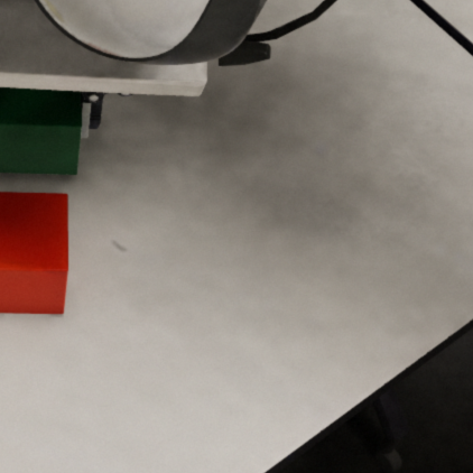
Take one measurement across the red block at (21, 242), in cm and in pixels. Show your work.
Real size ≈ 6.8 cm
Endpoints: (21, 193), (21, 313)
Size in the image = 313 - 193 = 120 px
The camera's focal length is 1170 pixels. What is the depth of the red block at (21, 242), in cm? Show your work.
Distance = focal length · real size / size in the image = 1170 · 6.8 / 120 = 66.3 cm
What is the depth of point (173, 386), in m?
0.635
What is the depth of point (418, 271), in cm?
69.0
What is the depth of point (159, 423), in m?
0.622
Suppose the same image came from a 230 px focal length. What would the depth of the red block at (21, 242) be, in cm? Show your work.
Distance = focal length · real size / size in the image = 230 · 6.8 / 120 = 13.0 cm
